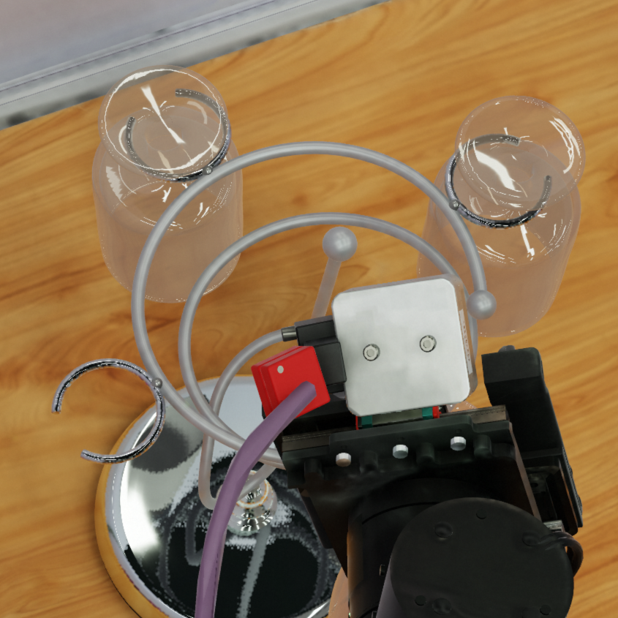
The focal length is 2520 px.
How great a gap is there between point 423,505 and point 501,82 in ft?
1.911

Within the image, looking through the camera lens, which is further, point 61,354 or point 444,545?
point 61,354

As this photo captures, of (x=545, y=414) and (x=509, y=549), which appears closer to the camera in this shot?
(x=509, y=549)

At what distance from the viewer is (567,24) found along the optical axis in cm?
143.1

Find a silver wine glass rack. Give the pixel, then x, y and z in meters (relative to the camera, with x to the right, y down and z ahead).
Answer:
(183, 428), at (-0.063, 0.061, 1.278)

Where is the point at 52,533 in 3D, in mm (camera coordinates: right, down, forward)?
(-129, 113, 1271)

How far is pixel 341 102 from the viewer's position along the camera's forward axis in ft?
4.575

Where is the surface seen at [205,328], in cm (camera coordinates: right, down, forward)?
(-5.4, 1.0, 132.8)

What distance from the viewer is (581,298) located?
4.452 feet

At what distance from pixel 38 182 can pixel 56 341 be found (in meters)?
0.094

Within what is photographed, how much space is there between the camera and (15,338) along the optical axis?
1314 mm

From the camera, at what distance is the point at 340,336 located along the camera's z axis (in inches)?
32.48

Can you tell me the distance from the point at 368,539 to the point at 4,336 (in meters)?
0.484

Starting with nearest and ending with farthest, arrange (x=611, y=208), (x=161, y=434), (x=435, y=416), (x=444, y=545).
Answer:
1. (x=444, y=545)
2. (x=435, y=416)
3. (x=161, y=434)
4. (x=611, y=208)

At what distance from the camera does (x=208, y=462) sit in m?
1.200

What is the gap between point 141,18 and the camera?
4.589 feet

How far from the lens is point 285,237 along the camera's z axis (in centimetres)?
135.5

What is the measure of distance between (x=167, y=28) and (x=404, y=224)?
0.180 meters
